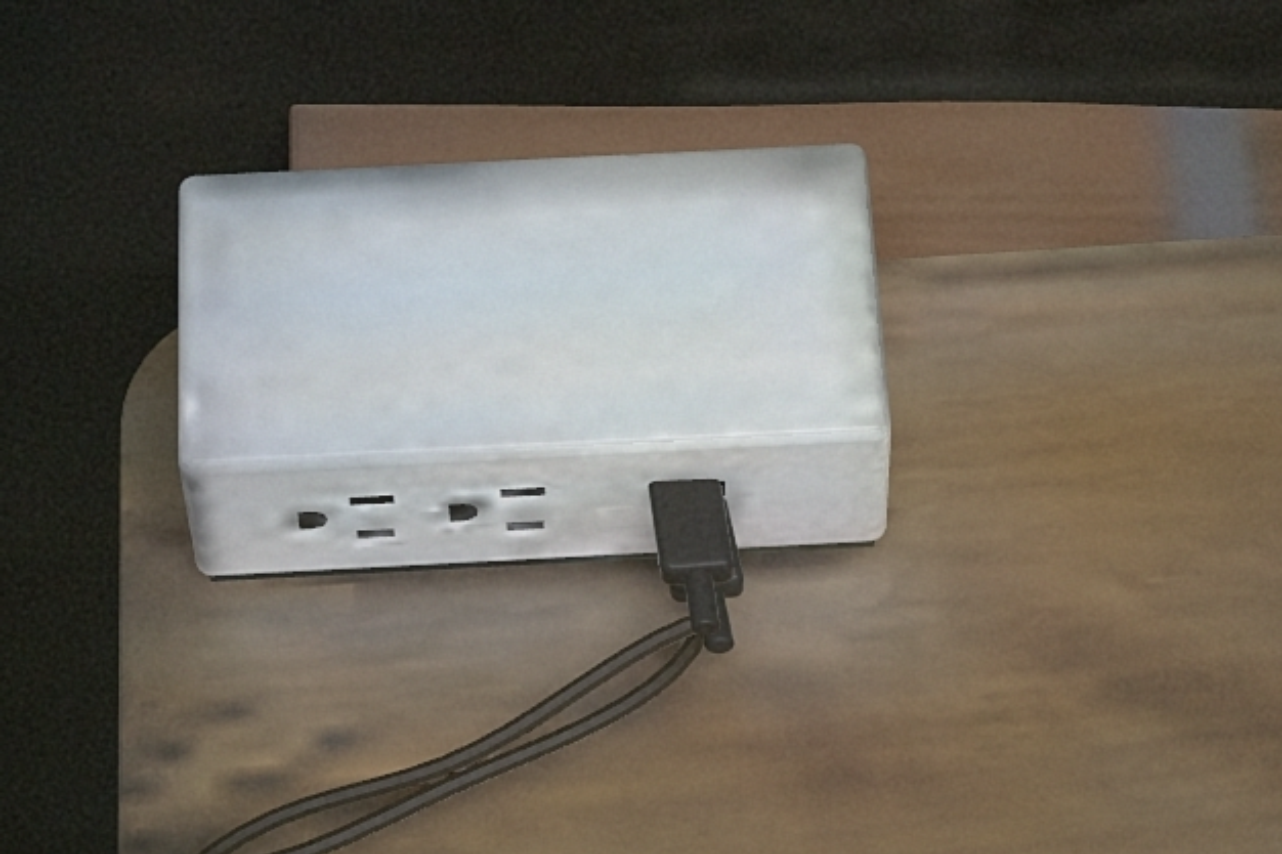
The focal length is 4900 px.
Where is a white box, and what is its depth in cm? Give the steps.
Pixel: (556, 306)
Opposite edges: (178, 379), (884, 344)
Size in pixels = √((884 − 178)² + (379 − 344)²) = 707 px
True size ≈ 14.0 cm
Depth = focal length × true size / size in pixels = 4900 × 14.0 / 707 = 97.0 cm
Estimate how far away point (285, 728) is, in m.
0.981
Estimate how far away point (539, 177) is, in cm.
99.6
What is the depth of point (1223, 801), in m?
0.974
